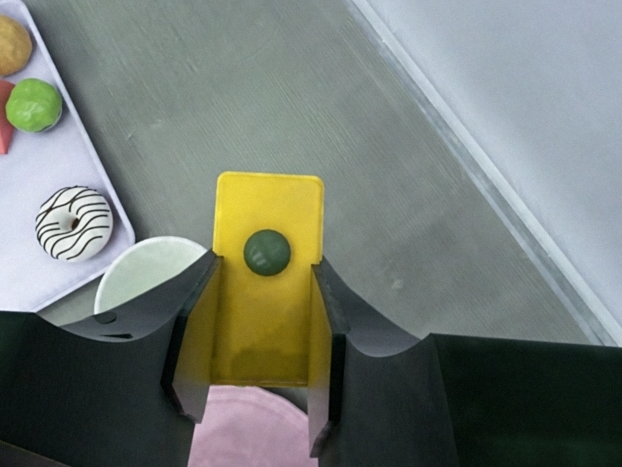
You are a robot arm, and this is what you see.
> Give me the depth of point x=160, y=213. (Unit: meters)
0.379 m.
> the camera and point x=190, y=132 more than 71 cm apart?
No.
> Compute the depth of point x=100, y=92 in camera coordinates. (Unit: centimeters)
41.0 cm.
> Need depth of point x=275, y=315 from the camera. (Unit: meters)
0.131 m.
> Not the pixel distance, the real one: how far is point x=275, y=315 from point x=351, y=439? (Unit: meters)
0.063 m.
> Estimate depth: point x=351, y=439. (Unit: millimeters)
71 mm.
